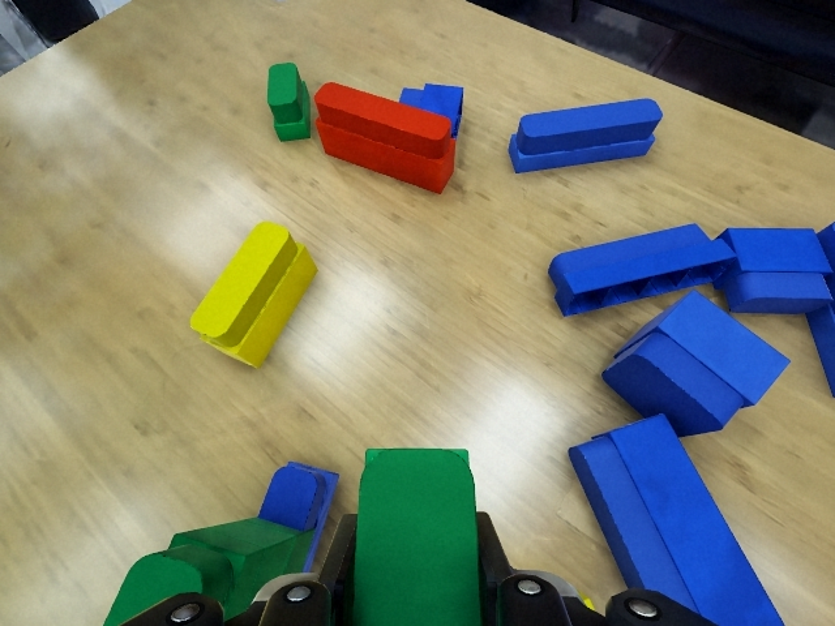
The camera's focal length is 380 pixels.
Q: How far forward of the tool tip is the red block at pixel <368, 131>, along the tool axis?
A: 18.7 cm
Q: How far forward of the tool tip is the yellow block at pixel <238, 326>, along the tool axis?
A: 13.1 cm
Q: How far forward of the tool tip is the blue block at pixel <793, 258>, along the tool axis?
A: 15.2 cm
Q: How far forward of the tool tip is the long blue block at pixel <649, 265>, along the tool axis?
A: 15.3 cm
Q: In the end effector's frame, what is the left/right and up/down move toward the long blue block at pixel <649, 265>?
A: right: 17.0 cm / up: 12.4 cm
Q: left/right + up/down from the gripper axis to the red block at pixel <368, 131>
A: left: 4.2 cm / up: 25.0 cm
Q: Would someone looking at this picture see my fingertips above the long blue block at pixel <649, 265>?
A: no
